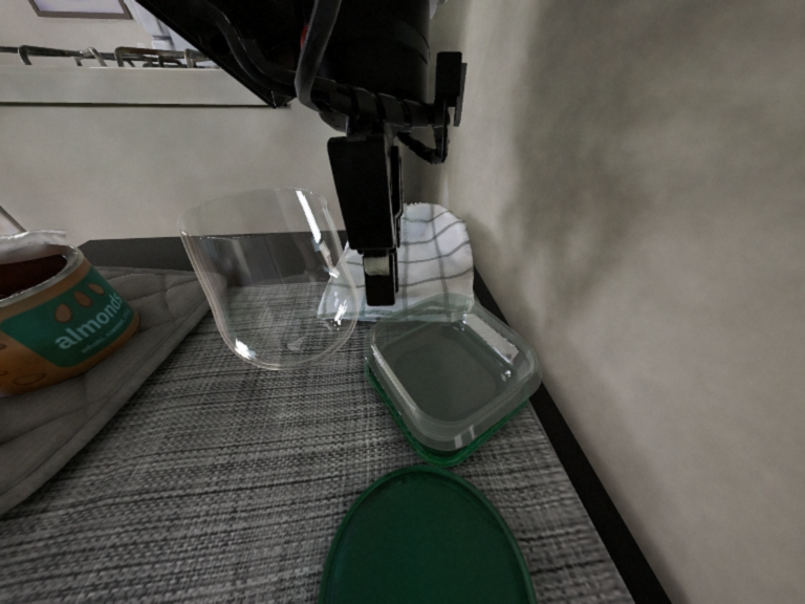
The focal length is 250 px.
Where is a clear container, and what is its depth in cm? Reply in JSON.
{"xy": [471, 364], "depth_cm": 17.9}
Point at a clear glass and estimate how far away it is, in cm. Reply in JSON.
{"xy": [280, 258], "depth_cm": 11.5}
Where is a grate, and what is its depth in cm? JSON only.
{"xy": [37, 50], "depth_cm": 37.2}
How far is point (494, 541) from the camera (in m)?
0.11
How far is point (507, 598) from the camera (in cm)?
10.0
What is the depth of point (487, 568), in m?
0.11
